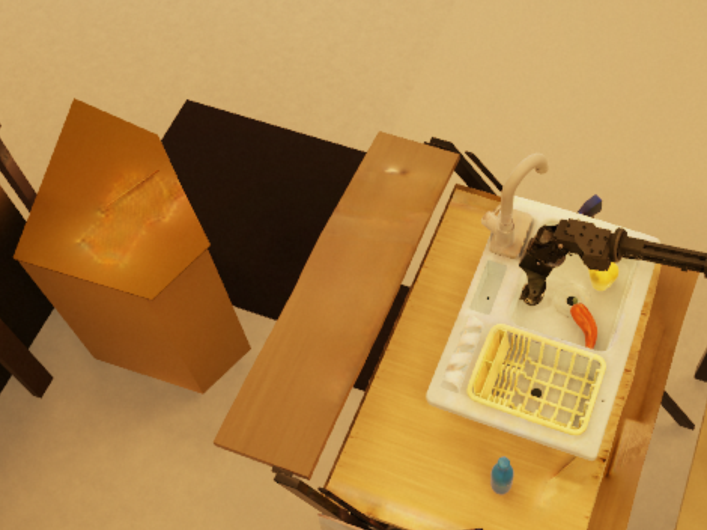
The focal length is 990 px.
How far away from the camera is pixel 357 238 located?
1612mm

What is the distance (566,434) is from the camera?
1.411 m

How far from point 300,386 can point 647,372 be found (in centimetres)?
54.9

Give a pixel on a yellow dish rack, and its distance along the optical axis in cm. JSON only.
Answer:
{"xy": [500, 347], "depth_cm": 148.2}

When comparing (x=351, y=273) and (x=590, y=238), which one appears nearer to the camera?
(x=590, y=238)

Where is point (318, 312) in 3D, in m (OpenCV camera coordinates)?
(-0.054, 0.074, 1.553)

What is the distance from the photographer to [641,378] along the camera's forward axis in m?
1.541

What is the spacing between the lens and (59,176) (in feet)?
7.028

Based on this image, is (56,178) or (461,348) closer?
(461,348)

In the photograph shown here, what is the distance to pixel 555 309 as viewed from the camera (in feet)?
5.169

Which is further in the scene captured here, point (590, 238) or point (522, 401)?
point (522, 401)

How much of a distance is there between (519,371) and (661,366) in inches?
9.91

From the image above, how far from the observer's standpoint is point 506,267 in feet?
5.119

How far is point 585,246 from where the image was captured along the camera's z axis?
131.2 cm

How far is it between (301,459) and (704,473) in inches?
23.97

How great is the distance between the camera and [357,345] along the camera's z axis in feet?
4.980

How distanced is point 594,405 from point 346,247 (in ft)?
1.535

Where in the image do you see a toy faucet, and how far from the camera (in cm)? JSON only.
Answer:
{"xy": [503, 238], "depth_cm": 154.0}

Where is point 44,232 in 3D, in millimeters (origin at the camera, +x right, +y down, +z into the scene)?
(-626, -66, 2075)
